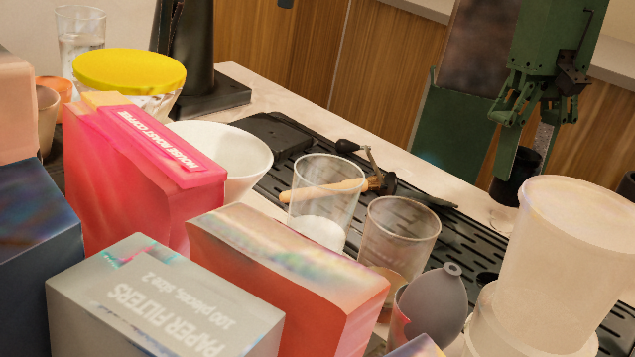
1. If I drew a straight line from the surface at (310, 331) to the grey rubber air blower at (429, 296), how long would it be, in cm? No need to be exact.
Roughly 12cm in a straight line.
2. So how far away from us is the grey rubber air blower at (429, 296) in this picture, in cm? No need to be exact.
Somewhere near 37cm.
3. What's the distance to the surface at (568, 77) from the camera position, in cm? No need to be exact.
Estimated at 59cm.
4. What's the camera-distance offset of the surface at (451, 254) beyond the surface at (171, 289), in cm? No need to be exact.
Approximately 35cm.
5. Give the depth of the surface at (527, 71) relative to the camera. Report lengths in cm. No need to be exact.
It's roughly 60cm from the lens.
6. Which of the surface at (310, 331) and the surface at (221, 40) is at the greater distance from the camera?
The surface at (221, 40) is more distant.
